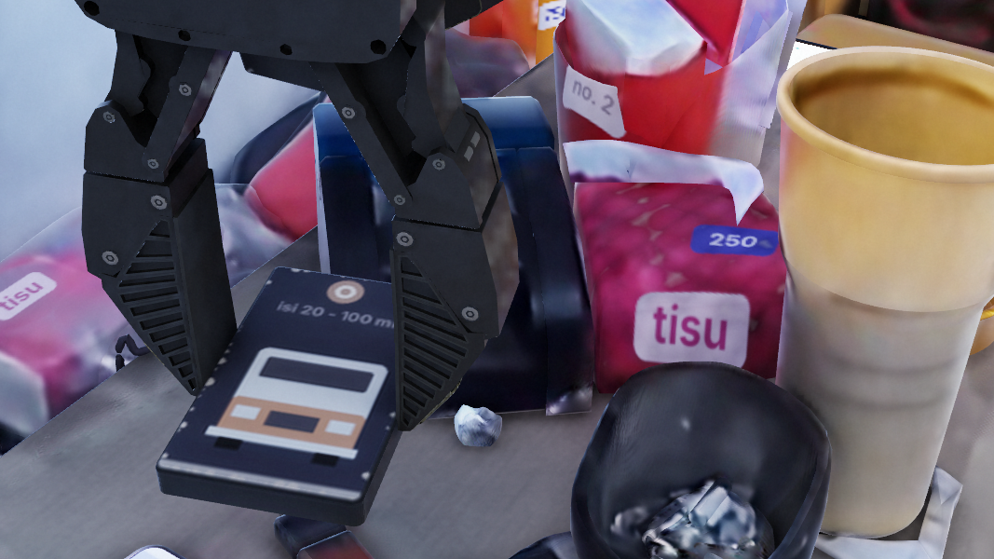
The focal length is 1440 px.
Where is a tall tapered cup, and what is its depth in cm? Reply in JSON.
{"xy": [894, 293], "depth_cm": 48.8}
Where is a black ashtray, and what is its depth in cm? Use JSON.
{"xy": [749, 432], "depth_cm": 54.5}
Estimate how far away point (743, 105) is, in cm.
76.6
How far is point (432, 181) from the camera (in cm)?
36.2
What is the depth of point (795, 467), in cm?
53.6
